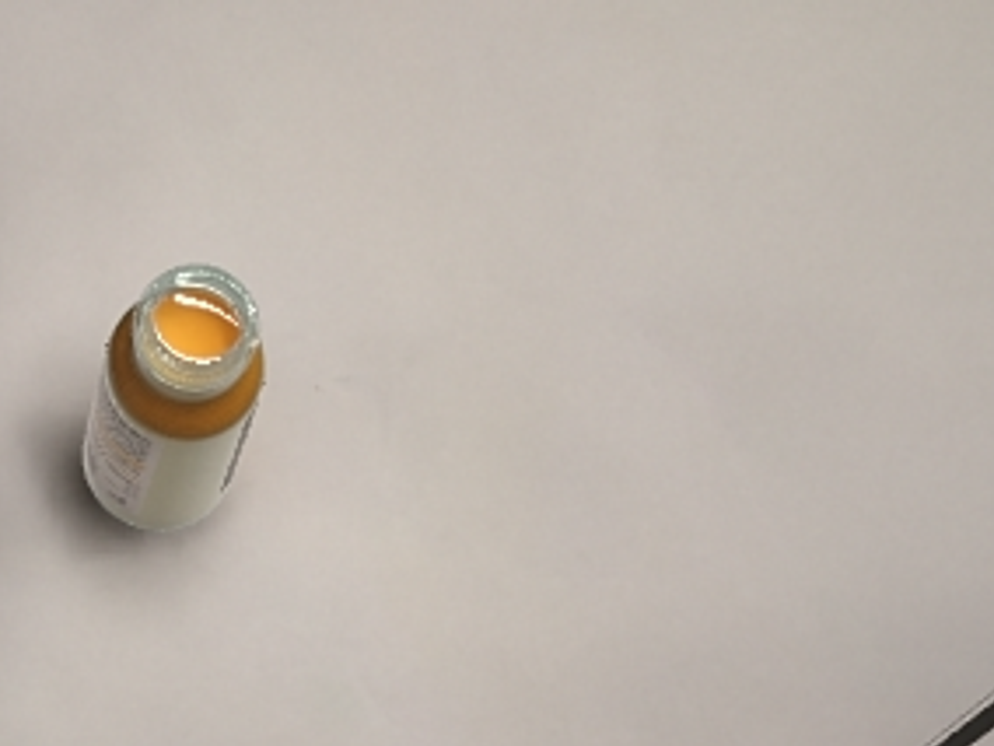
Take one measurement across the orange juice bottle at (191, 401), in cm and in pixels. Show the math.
Real size ≈ 5.3 cm
Opposite edges: (102, 372), (251, 421)
Size in pixels = √((251 - 102)² + (421 - 372)²) = 157 px
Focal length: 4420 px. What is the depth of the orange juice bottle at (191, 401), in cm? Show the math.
Distance = focal length × real size / size in pixels = 4420 × 5.3 / 157 = 149.2 cm
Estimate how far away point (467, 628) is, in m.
1.593
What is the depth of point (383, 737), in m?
1.581
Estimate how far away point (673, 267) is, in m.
1.632
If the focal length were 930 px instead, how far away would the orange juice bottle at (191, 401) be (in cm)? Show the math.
Distance = focal length × real size / size in pixels = 930 × 5.3 / 157 = 31.4 cm
